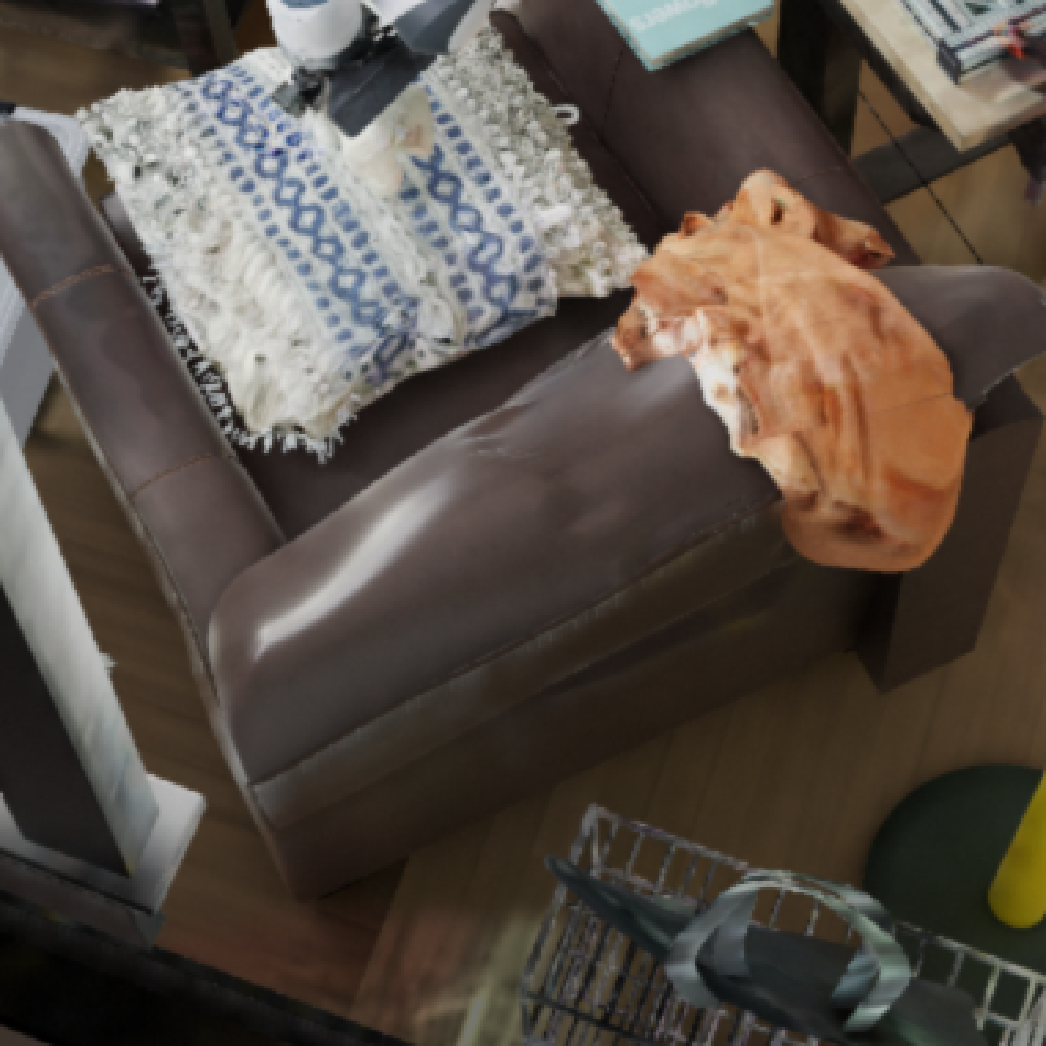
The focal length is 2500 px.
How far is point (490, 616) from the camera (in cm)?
225.9
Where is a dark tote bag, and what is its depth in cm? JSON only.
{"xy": [734, 970], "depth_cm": 211.4}
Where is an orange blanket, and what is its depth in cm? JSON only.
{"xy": [792, 393], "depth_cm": 230.2}
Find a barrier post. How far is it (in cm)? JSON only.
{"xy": [984, 885], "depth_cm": 286.0}
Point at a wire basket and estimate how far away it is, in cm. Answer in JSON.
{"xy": [528, 975], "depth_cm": 248.9}
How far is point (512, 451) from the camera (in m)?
2.367
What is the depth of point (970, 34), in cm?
258.5
